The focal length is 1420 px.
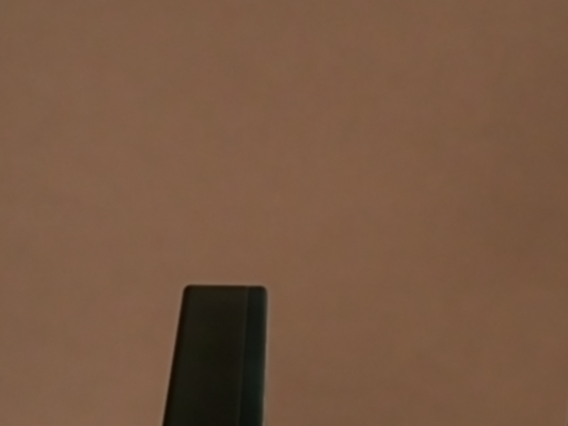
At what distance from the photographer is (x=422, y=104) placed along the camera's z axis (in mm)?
355

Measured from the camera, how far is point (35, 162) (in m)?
0.357

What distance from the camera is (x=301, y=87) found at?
1.154 feet

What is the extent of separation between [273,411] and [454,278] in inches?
2.45

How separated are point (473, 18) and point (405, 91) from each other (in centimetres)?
2.4

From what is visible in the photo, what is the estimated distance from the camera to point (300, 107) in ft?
1.161

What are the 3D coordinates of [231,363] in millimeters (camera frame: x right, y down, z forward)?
(-4, 11, 102)

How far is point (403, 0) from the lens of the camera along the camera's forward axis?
34.4 centimetres

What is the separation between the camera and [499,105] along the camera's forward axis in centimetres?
35.6

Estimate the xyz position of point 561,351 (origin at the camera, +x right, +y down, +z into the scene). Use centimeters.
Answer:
(7.5, 3.8, 38.5)

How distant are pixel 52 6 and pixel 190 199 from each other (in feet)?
0.193

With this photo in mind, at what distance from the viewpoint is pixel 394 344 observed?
382 mm

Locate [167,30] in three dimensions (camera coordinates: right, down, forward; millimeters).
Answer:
(-28, -44, 345)

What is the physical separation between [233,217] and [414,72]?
5.9 cm

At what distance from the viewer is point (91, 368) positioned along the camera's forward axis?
381mm

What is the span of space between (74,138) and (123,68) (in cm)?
2.2

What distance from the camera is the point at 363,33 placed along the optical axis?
1.139 feet
